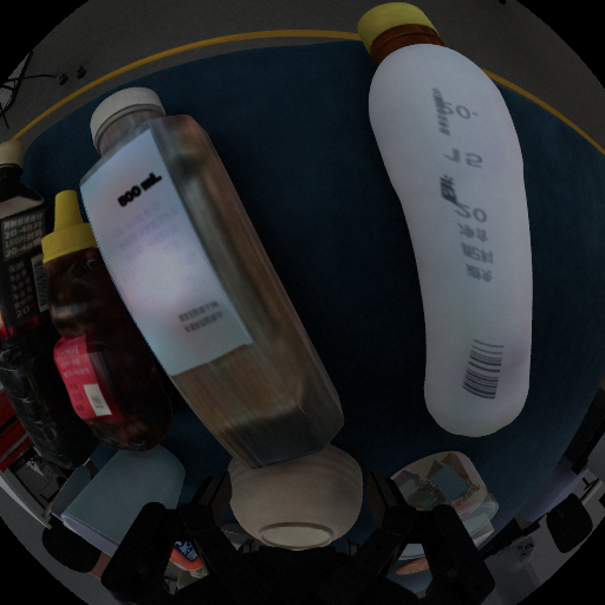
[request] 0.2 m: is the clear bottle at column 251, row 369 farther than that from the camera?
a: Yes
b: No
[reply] b
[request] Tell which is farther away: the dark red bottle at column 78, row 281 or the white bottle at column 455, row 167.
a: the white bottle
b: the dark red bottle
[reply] b
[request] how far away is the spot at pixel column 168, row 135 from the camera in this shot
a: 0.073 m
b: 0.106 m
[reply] a
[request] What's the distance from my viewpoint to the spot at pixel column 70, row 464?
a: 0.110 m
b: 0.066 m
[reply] a
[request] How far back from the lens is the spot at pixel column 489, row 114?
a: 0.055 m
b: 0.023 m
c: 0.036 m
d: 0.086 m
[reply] a
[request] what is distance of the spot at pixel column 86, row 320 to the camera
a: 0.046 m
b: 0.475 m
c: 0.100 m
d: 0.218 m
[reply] c
